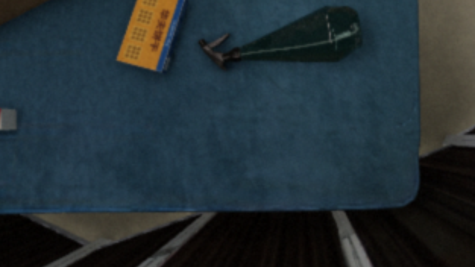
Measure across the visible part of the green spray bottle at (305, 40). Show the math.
True size: about 28.9 cm
Endpoints: (217, 64), (361, 26)
Size in the image = sqrt((361 - 217)^2 + (64 - 26)^2) = 149 px
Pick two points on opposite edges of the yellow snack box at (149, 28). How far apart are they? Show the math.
True size: about 10.0 cm
Endpoints: (129, 22), (177, 37)
Size in the image = sqrt((177 - 129)^2 + (37 - 22)^2) = 50 px
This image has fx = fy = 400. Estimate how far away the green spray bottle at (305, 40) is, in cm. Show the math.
Depth = focal length * true size / size in the image = 400 * 28.9 / 149 = 77.6 cm
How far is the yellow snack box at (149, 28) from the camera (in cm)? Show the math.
Depth = focal length * true size / size in the image = 400 * 10.0 / 50 = 80.0 cm
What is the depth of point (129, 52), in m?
0.805
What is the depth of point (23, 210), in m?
0.821
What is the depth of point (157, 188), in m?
0.812
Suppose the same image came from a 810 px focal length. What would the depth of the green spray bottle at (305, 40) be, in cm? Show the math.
Depth = focal length * true size / size in the image = 810 * 28.9 / 149 = 157.1 cm
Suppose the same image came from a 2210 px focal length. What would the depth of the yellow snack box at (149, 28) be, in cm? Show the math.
Depth = focal length * true size / size in the image = 2210 * 10.0 / 50 = 442.0 cm
